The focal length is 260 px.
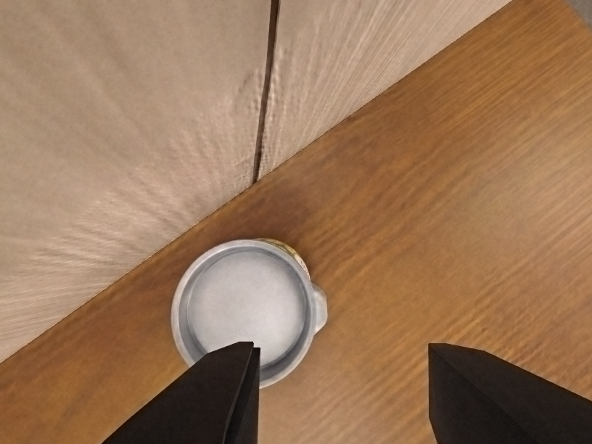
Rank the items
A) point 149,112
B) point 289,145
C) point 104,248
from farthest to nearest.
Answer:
point 289,145 → point 104,248 → point 149,112

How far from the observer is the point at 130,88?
0.181 feet

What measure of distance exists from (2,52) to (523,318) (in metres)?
0.255

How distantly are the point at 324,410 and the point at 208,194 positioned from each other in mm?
155

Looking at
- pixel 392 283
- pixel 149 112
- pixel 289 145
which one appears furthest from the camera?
pixel 392 283

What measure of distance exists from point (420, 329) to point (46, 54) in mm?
207

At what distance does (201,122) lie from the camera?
0.082 metres

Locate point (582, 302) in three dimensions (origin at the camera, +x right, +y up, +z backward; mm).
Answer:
(194, -53, -174)

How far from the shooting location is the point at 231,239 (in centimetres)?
18.1

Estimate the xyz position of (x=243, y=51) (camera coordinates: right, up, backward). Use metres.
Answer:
(-0.014, 0.045, -0.065)

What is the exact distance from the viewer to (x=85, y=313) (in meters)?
0.182

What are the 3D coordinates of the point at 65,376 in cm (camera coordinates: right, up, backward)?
(-14.9, -9.8, -18.1)

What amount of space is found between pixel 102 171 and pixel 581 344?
0.281 meters

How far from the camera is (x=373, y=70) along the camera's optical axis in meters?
0.132

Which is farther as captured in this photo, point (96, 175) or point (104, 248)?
point (104, 248)

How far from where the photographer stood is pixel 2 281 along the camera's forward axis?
0.309 feet

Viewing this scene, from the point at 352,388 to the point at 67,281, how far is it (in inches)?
6.79

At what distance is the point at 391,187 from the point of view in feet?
0.587

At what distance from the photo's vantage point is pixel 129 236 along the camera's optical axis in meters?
0.128

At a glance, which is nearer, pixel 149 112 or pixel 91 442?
pixel 149 112

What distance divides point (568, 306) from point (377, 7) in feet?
0.731

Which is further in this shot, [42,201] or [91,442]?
[91,442]

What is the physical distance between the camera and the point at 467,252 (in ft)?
0.580
